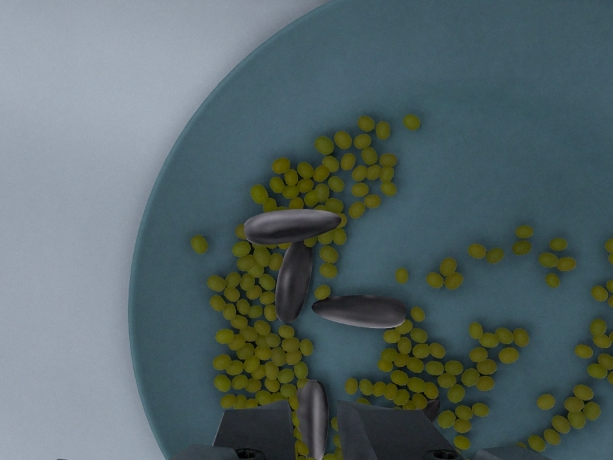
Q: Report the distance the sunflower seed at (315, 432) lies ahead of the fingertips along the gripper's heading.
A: It's 2.8 cm.
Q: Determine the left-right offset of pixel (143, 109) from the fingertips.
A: 4.9 cm to the left, more or less.
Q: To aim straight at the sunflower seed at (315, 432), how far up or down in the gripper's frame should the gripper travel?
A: 1.2 cm down relative to the gripper axis.
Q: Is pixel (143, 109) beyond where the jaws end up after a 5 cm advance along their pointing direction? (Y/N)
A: N
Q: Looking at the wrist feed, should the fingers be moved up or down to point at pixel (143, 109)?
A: Up, in its own frame.
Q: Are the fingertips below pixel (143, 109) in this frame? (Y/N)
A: Y.
